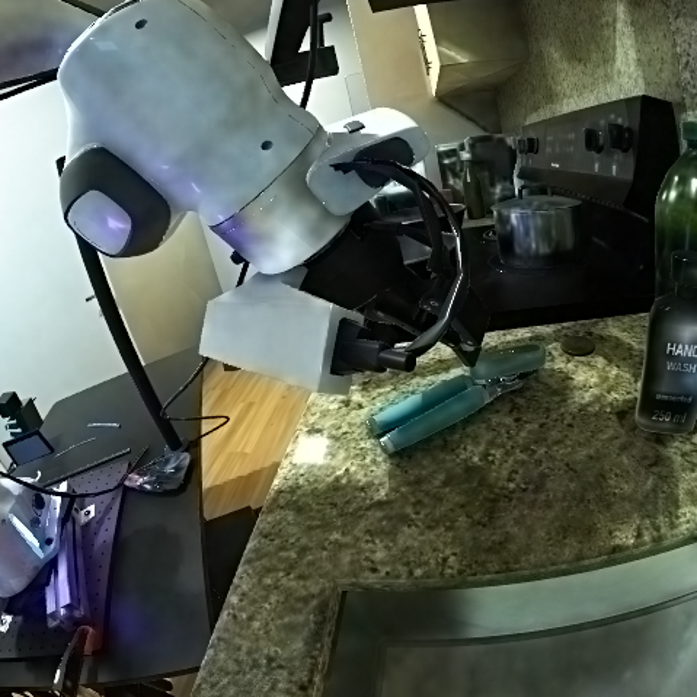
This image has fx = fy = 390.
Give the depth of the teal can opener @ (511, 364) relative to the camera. The depth is 385 mm.
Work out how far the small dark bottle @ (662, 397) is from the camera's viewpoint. Looks like 262 mm.
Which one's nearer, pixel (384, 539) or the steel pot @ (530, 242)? Pixel (384, 539), I think.
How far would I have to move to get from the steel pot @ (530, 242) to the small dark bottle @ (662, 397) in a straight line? They're about 492 mm apart.
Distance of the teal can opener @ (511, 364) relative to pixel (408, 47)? Approximately 1865 mm.
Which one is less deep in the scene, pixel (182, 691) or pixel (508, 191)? Pixel (182, 691), by the look of it.
